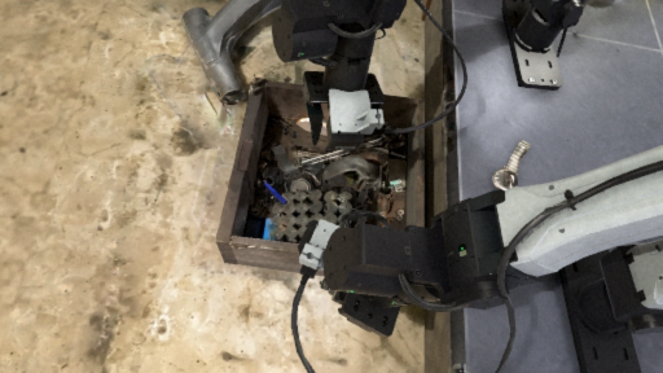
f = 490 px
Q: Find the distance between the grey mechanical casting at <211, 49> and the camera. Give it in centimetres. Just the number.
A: 91.4
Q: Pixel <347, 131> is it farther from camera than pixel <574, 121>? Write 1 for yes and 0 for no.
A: 0
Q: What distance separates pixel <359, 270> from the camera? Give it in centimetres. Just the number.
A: 41.3
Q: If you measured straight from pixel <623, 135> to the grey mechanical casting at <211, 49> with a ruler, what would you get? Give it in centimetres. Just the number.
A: 72.7
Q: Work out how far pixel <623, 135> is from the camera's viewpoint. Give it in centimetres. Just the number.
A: 80.4
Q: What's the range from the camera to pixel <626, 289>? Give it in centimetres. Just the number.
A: 50.8
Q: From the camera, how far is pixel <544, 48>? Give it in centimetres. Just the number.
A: 82.3
